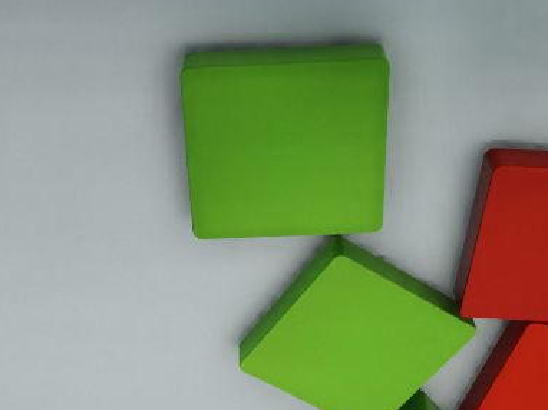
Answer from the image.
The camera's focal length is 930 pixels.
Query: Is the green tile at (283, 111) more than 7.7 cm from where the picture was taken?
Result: yes
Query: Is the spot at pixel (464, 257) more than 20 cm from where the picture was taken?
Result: no
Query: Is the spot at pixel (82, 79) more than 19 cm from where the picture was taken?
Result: no
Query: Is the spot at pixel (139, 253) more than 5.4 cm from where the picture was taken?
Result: yes
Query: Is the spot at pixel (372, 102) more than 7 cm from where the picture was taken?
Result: yes
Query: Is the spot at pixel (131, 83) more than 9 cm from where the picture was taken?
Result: yes
